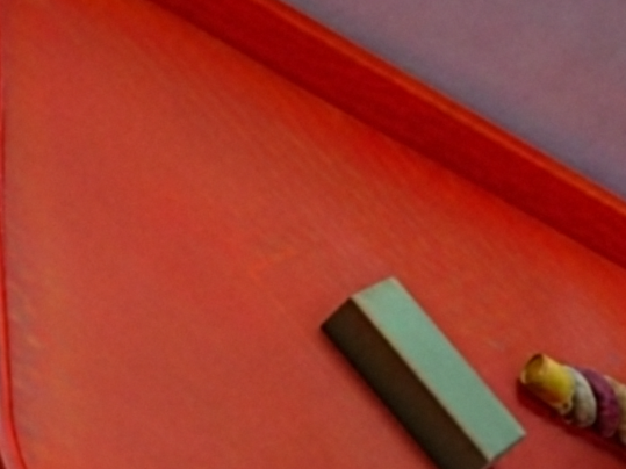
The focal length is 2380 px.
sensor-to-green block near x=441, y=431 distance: 66.1 cm.
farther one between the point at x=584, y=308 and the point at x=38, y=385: The point at x=584, y=308.
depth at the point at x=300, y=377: 64.9 cm.
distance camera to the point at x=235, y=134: 71.7 cm.
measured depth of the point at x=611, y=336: 79.7 cm.
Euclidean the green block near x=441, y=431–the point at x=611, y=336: 15.2 cm.
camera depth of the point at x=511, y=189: 81.3 cm.
